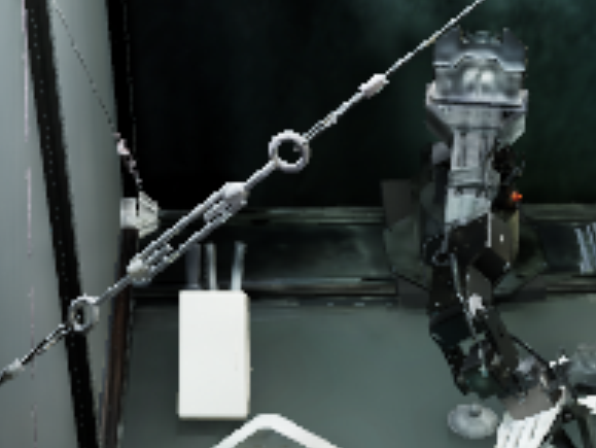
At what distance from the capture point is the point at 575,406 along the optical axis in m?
1.411

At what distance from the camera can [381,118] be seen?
2.042 metres

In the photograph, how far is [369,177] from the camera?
2.101 m

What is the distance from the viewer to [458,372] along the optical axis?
4.476ft

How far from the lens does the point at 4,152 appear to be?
111.7cm

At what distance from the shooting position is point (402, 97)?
2.026 metres

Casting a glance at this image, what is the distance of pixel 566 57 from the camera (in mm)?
1963

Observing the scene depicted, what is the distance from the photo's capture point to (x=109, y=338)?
1.848 meters

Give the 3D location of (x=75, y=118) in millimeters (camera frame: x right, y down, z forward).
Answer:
(-225, -105, 1548)

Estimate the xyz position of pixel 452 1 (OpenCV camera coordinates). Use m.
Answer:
(0.200, -0.285, 1.960)

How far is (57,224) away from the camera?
4.346 ft

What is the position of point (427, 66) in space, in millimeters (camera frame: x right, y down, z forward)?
(172, -206, 1999)
